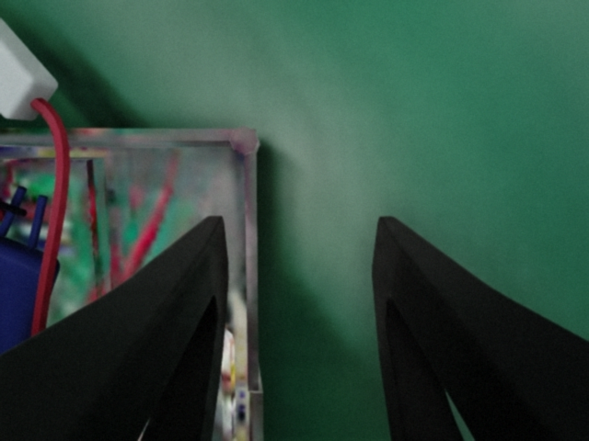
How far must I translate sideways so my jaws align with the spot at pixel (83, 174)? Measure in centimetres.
left 4.1

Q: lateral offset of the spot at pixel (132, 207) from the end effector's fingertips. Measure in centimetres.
left 3.6

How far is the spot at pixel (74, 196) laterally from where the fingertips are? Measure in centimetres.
left 4.4

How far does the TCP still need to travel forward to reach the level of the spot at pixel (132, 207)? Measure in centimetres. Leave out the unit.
1.4

